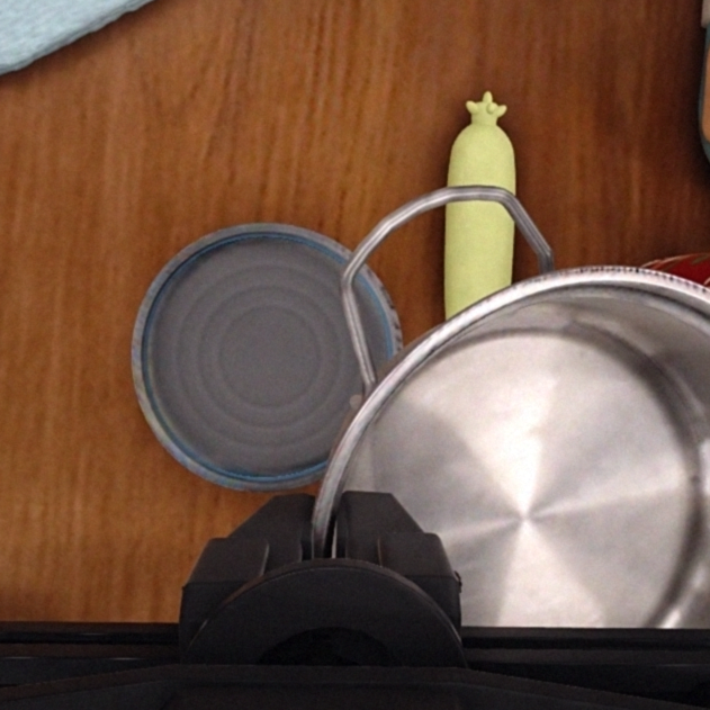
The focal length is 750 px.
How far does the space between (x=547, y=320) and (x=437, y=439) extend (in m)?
0.033

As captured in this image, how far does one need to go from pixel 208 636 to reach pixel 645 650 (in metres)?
0.052

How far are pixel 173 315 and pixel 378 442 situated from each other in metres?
0.067

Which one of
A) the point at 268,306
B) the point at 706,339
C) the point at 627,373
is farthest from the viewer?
the point at 268,306

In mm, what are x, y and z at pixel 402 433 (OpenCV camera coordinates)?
(9, 16, 147)

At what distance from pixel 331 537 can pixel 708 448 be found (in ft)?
0.291

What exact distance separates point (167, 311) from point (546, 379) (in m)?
0.092

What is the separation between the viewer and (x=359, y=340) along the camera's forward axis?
11.5 centimetres

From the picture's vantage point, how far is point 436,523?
150mm

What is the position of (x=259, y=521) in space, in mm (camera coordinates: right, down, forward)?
(-14, 25, 113)

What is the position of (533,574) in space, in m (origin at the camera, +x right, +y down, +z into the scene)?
(0.037, 0.046, 0.156)

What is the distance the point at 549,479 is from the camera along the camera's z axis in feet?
0.508

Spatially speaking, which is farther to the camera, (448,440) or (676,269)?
(676,269)

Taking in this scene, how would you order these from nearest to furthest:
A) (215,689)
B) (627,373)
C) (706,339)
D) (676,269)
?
(215,689) < (706,339) < (627,373) < (676,269)

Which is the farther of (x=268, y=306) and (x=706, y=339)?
(x=268, y=306)

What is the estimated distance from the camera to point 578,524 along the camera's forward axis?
0.157 meters

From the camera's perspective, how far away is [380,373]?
0.445ft

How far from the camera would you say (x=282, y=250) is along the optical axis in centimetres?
18.8

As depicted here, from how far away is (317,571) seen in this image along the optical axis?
77mm

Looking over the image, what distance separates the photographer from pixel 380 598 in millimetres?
77

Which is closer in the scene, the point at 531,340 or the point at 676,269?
the point at 531,340

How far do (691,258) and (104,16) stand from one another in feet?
0.639

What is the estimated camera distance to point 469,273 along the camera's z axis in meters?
0.237
